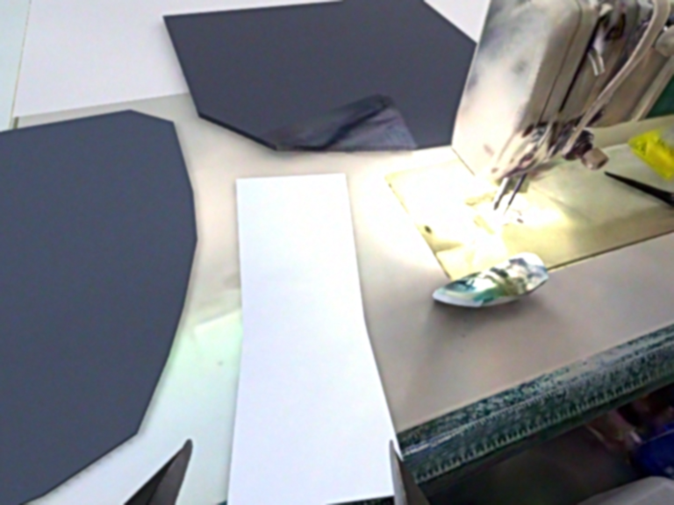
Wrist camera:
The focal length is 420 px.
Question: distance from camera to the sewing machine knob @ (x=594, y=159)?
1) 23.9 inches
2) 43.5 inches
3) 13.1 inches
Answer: 3) 13.1 inches

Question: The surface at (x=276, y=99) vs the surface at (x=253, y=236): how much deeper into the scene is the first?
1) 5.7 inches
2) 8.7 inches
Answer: 1) 5.7 inches

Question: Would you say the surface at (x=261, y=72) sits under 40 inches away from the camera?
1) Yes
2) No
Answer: 1) Yes

